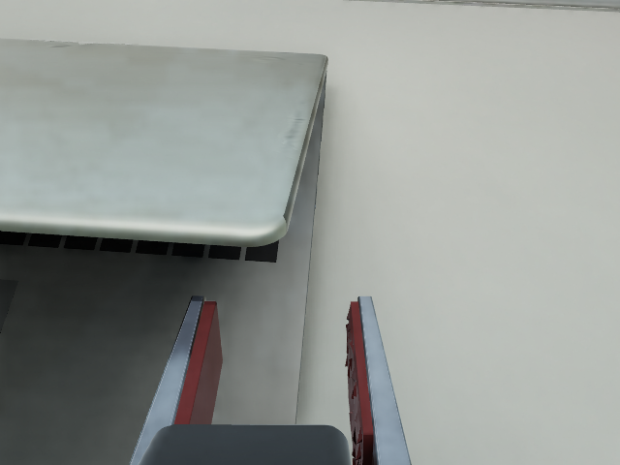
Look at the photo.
Prompt: Is pixel (17, 216) nearer to the camera than pixel (82, 37), or the other way round? Reply in plain English.
Response: I'd say pixel (17, 216).

Prompt: Is pixel (362, 323) nearer to the camera than pixel (163, 345), or the other way round? Reply in plain English.
Response: I'd say pixel (362, 323).

Prompt: Is pixel (186, 117) nearer to the camera than pixel (173, 81), or the other way round? Reply in plain English.
Response: I'd say pixel (186, 117).

Prompt: How far is it from pixel (362, 323) over to pixel (617, 316) (m)? Reply in plain English.
Response: Around 0.204m, point to point.

Prompt: Has pixel (617, 316) got more than 0.4m of space between it and the camera? Write 1 for yes and 0 for no.
Response: 0

